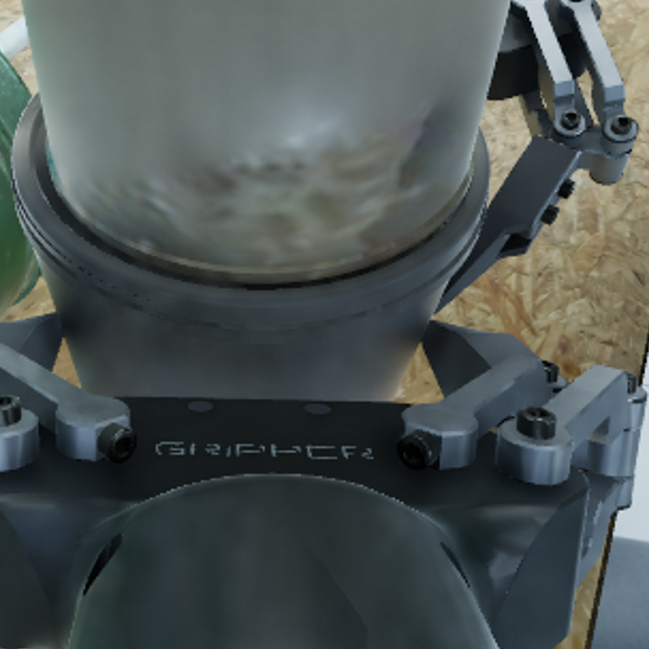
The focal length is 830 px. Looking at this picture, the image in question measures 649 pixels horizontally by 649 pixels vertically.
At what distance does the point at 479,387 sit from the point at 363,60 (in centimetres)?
5.7

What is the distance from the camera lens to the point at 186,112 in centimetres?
14.1

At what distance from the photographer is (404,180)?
165 millimetres

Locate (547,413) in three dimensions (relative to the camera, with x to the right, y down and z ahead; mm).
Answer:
(31, 12, 126)

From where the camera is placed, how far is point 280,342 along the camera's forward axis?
175 mm

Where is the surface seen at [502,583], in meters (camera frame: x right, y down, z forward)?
(0.022, 0.033, 0.114)

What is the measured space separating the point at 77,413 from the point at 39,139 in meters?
0.104

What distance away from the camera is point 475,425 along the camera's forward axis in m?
0.128

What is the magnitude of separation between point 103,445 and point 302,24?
2.82 inches

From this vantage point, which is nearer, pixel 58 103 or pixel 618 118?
pixel 58 103

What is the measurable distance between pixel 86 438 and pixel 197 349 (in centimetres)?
6.3

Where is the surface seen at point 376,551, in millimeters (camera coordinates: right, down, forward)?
(5, 22, 85)

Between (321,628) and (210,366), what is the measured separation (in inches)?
4.61

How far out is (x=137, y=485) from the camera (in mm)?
115

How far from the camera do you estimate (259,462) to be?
0.124m

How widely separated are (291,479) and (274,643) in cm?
2.7

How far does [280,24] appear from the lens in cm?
12.8

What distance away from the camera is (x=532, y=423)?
0.124 meters

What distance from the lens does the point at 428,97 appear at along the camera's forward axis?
0.152 meters
